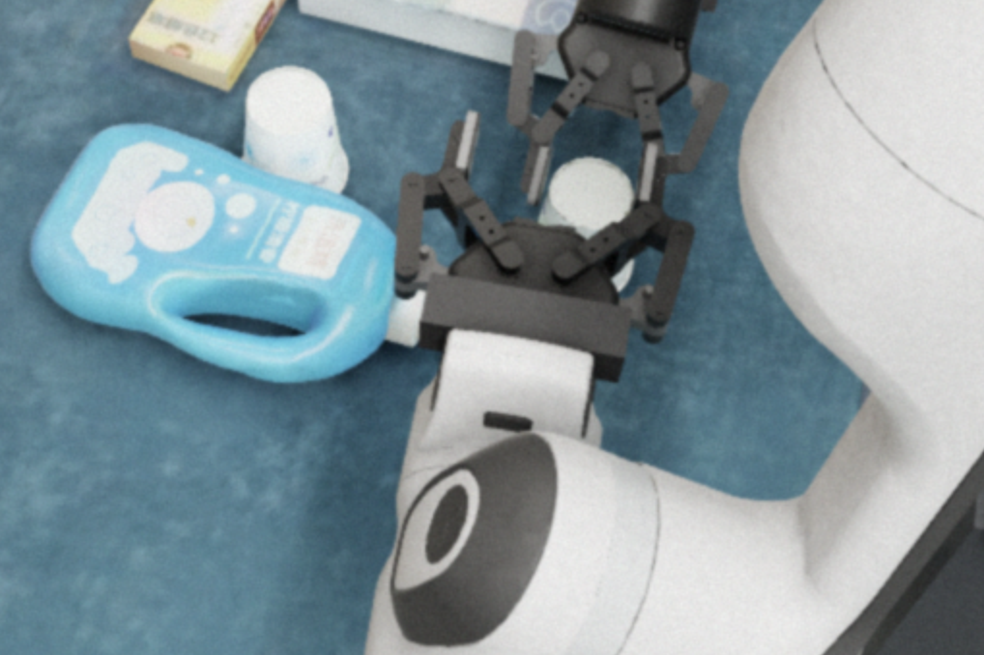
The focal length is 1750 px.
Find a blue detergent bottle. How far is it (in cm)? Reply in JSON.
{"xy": [151, 207], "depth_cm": 107.3}
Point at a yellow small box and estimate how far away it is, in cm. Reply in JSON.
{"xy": [174, 28], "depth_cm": 119.9}
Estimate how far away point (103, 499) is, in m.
1.041
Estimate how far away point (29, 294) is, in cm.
110.7
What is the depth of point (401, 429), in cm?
108.3
